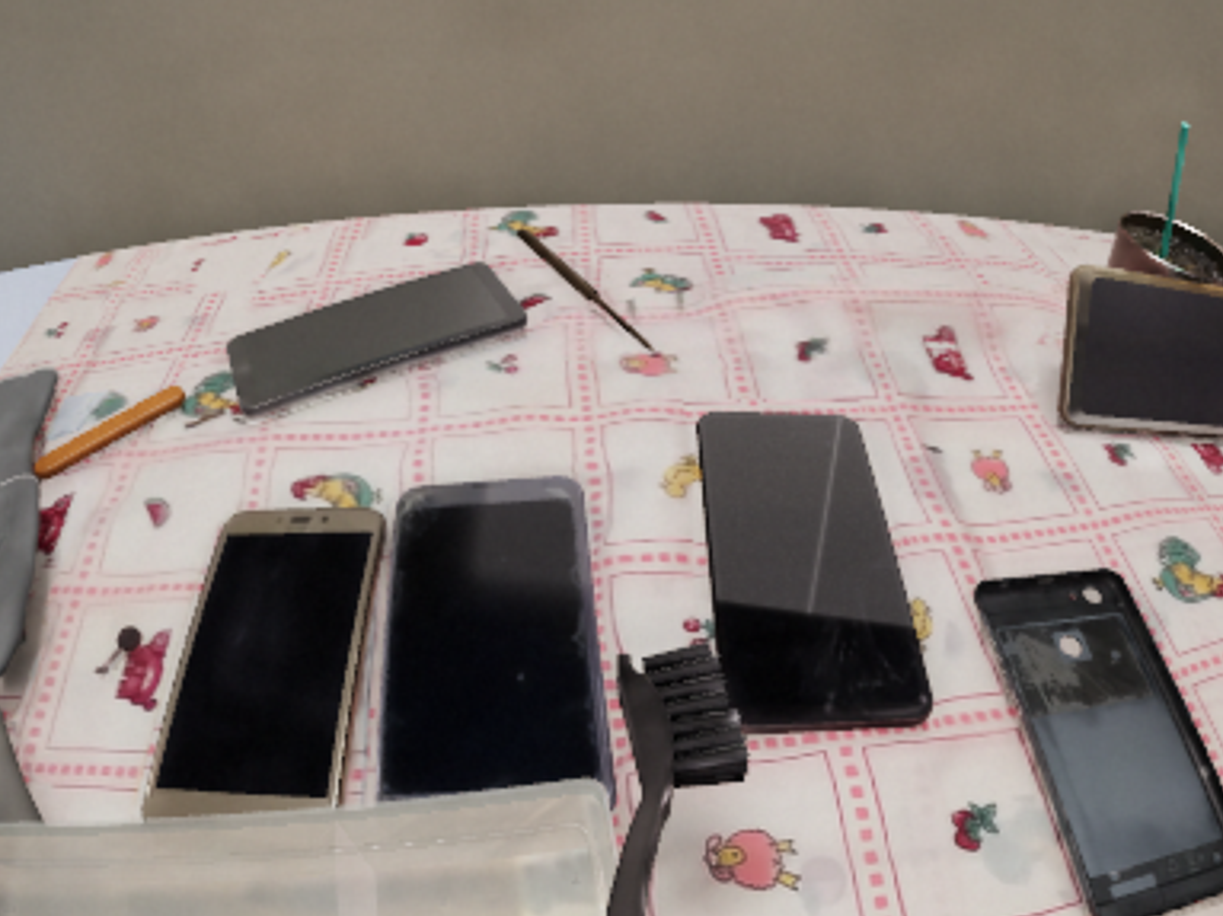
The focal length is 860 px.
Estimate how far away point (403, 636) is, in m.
0.30
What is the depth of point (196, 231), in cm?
51.4
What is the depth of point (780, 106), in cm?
50.8
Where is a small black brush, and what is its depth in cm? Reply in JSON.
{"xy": [684, 700], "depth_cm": 20.7}
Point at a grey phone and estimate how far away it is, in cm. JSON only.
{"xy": [458, 323], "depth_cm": 42.8}
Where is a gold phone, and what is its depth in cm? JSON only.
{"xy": [225, 716], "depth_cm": 26.9}
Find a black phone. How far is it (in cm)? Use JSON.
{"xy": [787, 639], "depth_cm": 30.9}
